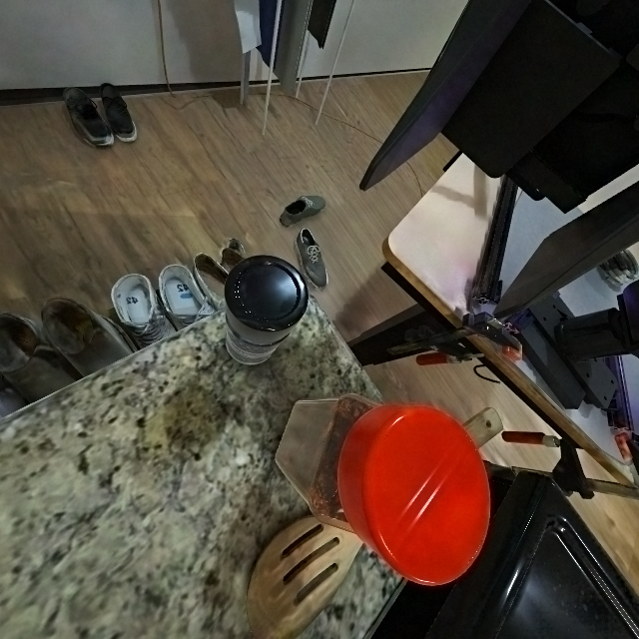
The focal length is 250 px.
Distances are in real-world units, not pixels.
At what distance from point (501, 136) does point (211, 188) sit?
1388mm

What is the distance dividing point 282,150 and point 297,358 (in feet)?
5.259

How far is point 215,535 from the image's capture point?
18.1 centimetres

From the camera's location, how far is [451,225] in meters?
0.418

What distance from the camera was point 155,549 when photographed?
0.554 ft

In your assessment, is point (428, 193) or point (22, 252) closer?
point (428, 193)

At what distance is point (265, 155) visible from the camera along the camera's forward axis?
1.405 m

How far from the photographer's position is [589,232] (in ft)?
0.301

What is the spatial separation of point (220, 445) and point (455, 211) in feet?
1.594

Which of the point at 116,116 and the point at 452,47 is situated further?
the point at 116,116

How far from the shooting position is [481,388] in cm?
140.5

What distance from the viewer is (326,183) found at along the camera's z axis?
4.905 feet

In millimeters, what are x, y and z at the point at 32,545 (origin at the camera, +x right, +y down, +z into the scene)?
(-174, 137, 152)

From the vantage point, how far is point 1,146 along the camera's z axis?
38.78 inches

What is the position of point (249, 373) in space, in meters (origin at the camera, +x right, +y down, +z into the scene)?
(-0.062, 0.048, 0.222)

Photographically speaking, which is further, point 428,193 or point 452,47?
point 428,193

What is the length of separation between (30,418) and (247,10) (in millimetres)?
1611

